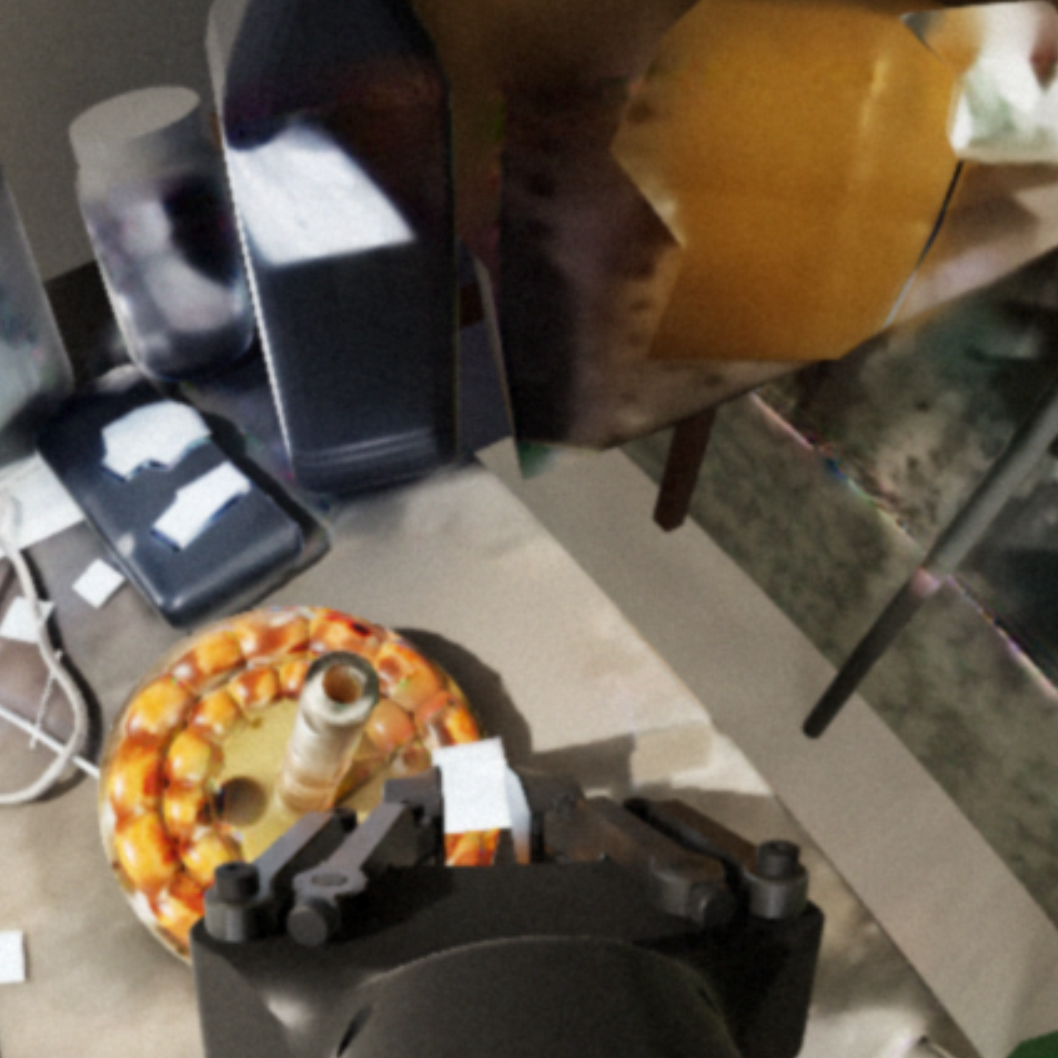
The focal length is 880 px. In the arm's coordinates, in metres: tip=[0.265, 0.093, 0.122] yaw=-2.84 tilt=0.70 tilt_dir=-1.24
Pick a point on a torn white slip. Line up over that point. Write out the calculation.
Torn white slip: pixel (153, 425)
Spot straight below the gripper: (469, 833)
Gap right in the picture ≈ -0.136 m
Gap up in the picture ≈ 0.193 m
Picture right, in the arm's axes = (cos(yaw), sin(yaw)) = (cos(-2.84), sin(-2.84)) = (-0.955, -0.297)
Picture up, in the arm's axes = (-sin(yaw), cos(yaw)) = (0.297, -0.955)
Move = gap right × picture right + gap up × picture up = -0.136 × (-0.955, -0.297) + 0.193 × (0.297, -0.955) = (0.187, -0.144) m
Goal = tip + move = (0.265, 0.093) + (0.187, -0.144) = (0.452, -0.051) m
Length of the move = √(0.187² + (-0.144)²) = 0.236 m
Lined up to begin with (within 0.02 m)? 0.236 ≥ 0.02, so no
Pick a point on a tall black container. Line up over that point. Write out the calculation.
Tall black container: pixel (323, 185)
Spot straight below the gripper: (469, 833)
Gap right in the picture ≈ -0.040 m
Gap up in the picture ≈ 0.162 m
Picture right, in the arm's axes = (cos(yaw), sin(yaw)) = (cos(-2.84), sin(-2.84)) = (-0.955, -0.297)
Picture up, in the arm's axes = (-sin(yaw), cos(yaw)) = (0.297, -0.955)
Move = gap right × picture right + gap up × picture up = -0.040 × (-0.955, -0.297) + 0.162 × (0.297, -0.955) = (0.086, -0.143) m
Goal = tip + move = (0.265, 0.093) + (0.086, -0.143) = (0.351, -0.050) m
Length of the move = √(0.086² + (-0.143)²) = 0.167 m
Lined up to begin with (within 0.02 m)? 0.167 ≥ 0.02, so no
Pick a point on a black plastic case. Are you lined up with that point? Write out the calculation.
Black plastic case: pixel (223, 545)
Spot straight below the gripper: (469, 833)
Gap right in the picture ≈ -0.093 m
Gap up in the picture ≈ 0.122 m
Picture right, in the arm's axes = (cos(yaw), sin(yaw)) = (cos(-2.84), sin(-2.84)) = (-0.955, -0.297)
Picture up, in the arm's axes = (-sin(yaw), cos(yaw)) = (0.297, -0.955)
Move = gap right × picture right + gap up × picture up = -0.093 × (-0.955, -0.297) + 0.122 × (0.297, -0.955) = (0.125, -0.089) m
Goal = tip + move = (0.265, 0.093) + (0.125, -0.089) = (0.390, 0.004) m
Length of the move = √(0.125² + (-0.089)²) = 0.153 m
Lined up (within 0.02 m)? 0.153 ≥ 0.02, so no
